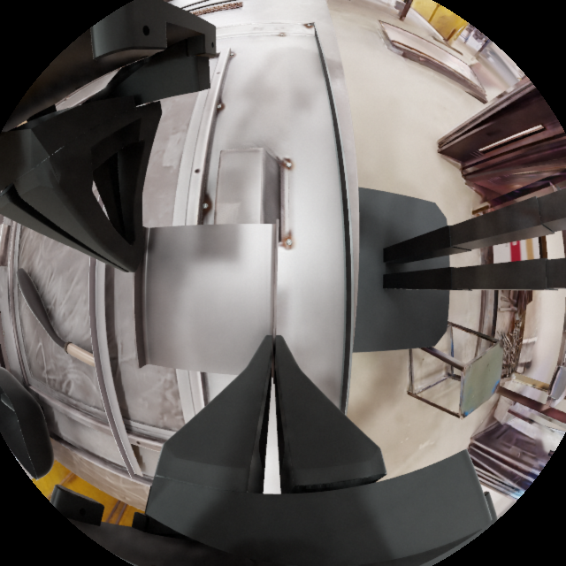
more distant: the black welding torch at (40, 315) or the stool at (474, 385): The stool
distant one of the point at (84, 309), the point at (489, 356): The point at (489, 356)
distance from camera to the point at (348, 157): 24.7 cm
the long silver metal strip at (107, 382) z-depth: 21.4 cm
